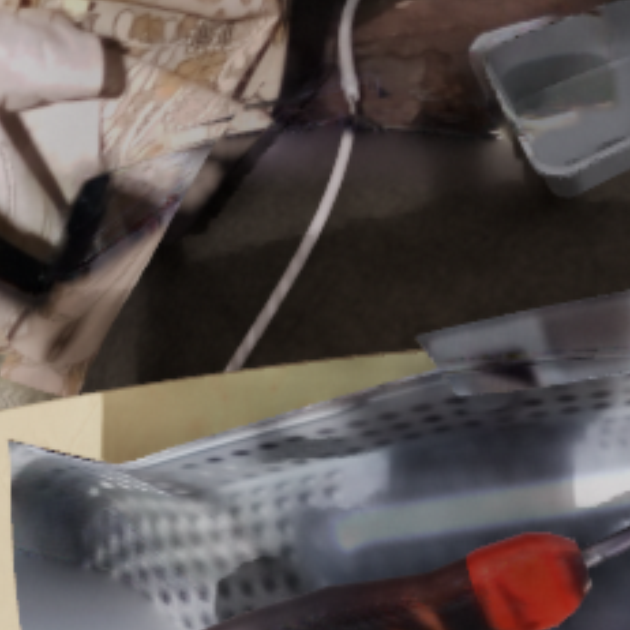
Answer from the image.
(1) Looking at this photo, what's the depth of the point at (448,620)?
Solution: 9.4 centimetres
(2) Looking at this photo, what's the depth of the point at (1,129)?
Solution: 45.2 centimetres
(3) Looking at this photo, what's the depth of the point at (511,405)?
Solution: 11.2 centimetres
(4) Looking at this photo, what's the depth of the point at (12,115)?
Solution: 45.5 centimetres
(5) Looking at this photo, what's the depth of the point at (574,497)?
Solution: 11.3 centimetres
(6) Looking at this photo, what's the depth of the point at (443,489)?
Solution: 12.7 centimetres
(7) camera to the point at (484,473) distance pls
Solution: 12.4 centimetres
